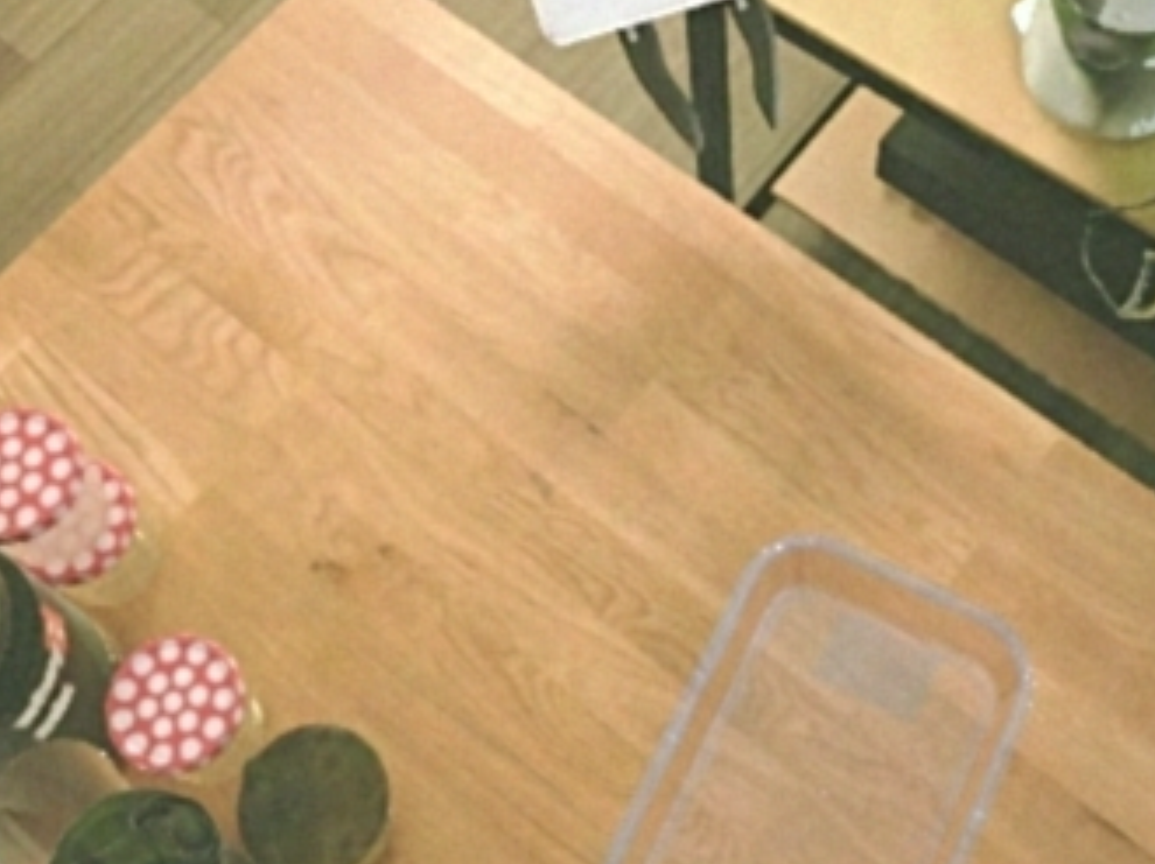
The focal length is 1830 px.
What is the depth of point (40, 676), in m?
1.065
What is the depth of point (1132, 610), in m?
1.208
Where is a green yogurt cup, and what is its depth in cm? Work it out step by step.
Location: (327, 806)
Edge pixels: (238, 804), (388, 804)
Size in the image = 388 - 238 = 150 px
True size ≈ 9.2 cm
Distance = focal length · true size / size in the image = 1830 · 9.2 / 150 = 112.2 cm
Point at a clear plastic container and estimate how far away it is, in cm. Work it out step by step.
Location: (813, 788)
Edge pixels: (668, 720), (969, 862)
Size in the image = √((969 - 668)² + (862 - 720)²) = 333 px
True size ≈ 19.4 cm
Distance = focal length · true size / size in the image = 1830 · 19.4 / 333 = 106.6 cm
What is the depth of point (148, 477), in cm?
130.3
